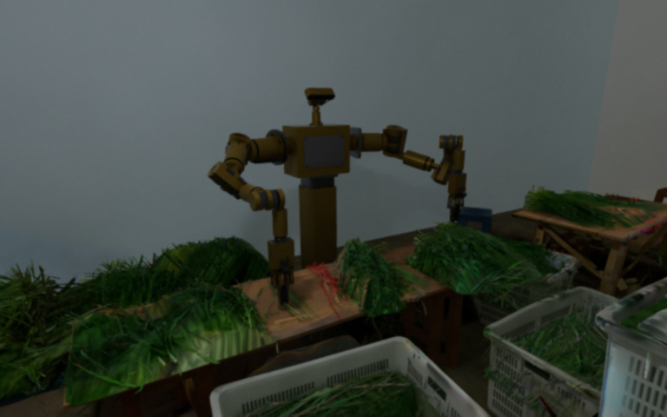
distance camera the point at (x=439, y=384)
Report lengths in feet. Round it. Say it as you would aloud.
four feet
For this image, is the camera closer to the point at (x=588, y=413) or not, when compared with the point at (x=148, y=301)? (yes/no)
yes
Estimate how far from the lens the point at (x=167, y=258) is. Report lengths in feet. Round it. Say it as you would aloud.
eight feet
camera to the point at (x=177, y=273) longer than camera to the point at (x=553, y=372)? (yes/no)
yes
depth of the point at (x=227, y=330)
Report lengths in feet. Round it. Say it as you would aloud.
four feet
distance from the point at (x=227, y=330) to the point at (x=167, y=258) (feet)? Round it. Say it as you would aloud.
four feet
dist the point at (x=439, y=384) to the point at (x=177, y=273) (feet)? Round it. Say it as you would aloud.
five feet
